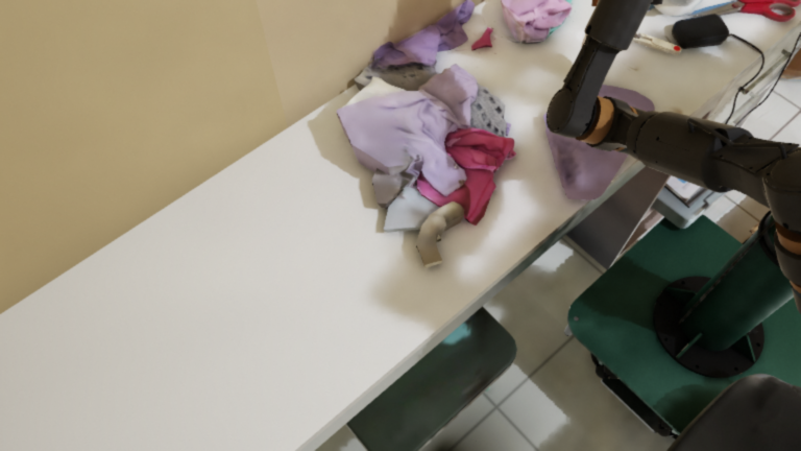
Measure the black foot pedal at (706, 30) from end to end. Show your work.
Real span: about 9.9 cm
Edge pixels: (672, 37), (727, 27)
Span in the image = sqrt((727 - 672)^2 + (37 - 27)^2) = 56 px
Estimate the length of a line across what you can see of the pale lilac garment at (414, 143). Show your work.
Real span: about 19.3 cm
Edge pixels: (361, 164), (470, 122)
Span in the image = sqrt((470 - 361)^2 + (164 - 122)^2) = 117 px
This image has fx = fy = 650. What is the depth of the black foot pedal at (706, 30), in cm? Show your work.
Distance from the camera = focal length * real span / span in the image = 650 * 9.9 / 56 = 114.9 cm
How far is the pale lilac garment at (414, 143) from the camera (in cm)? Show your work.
Distance from the camera = focal length * real span / span in the image = 650 * 19.3 / 117 = 107.2 cm
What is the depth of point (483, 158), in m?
1.04
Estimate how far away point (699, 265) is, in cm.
160.7
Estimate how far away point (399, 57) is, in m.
1.16
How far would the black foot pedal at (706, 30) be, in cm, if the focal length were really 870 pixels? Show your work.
Distance from the camera = focal length * real span / span in the image = 870 * 9.9 / 56 = 153.8 cm
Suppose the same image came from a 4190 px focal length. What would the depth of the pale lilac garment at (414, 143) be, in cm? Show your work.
Distance from the camera = focal length * real span / span in the image = 4190 * 19.3 / 117 = 691.2 cm
